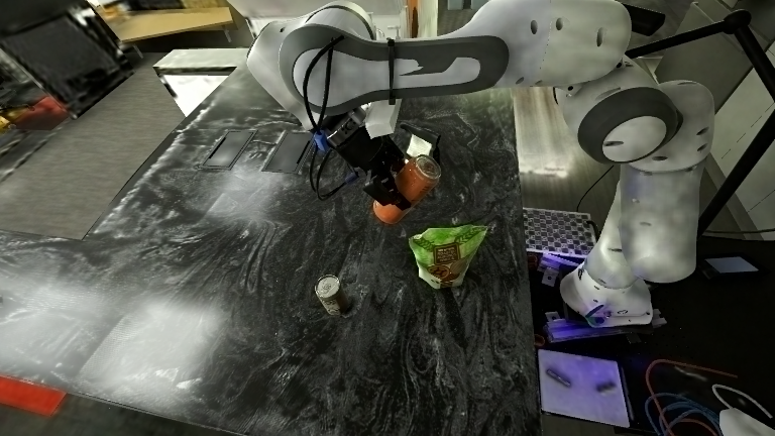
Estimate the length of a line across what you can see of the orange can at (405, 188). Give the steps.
Physical size ≈ 15.8 cm
Endpoints: (378, 216), (434, 160)
Apparent size = √((434 - 378)² + (216 - 160)²) = 79 px
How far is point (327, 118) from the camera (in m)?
0.49
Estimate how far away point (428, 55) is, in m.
0.35
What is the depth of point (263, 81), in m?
0.46
